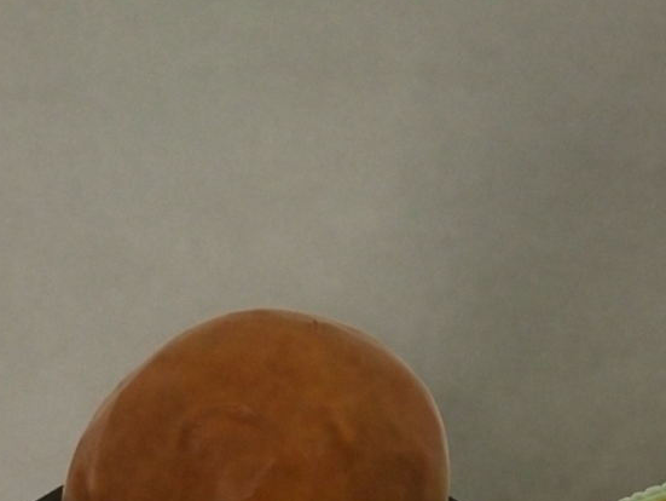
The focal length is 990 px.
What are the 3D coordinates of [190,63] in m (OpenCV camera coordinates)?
(-0.034, -0.044, 0.235)

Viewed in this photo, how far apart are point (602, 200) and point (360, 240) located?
2.40 inches

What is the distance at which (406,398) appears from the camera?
14.5cm

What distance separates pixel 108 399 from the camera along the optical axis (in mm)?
157

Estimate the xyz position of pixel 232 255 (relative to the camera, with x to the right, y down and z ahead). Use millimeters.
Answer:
(-25, 1, 249)

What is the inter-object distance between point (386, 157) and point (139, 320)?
0.245 feet

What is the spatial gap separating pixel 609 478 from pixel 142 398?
174mm

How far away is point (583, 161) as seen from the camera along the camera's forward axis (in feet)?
0.824

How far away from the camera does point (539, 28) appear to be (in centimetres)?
24.1

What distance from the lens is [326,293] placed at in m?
0.255

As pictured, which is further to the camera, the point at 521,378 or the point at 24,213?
the point at 521,378

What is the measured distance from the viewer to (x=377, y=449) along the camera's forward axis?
0.445 feet

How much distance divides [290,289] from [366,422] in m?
0.119

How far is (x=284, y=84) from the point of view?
238mm

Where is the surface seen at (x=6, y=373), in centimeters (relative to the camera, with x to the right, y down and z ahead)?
(-8.5, 3.2, 25.2)

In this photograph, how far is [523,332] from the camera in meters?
0.263

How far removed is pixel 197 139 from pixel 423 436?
11.9 cm

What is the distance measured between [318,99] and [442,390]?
84mm

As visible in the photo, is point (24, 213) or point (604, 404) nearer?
point (24, 213)

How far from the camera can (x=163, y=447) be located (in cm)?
14.0
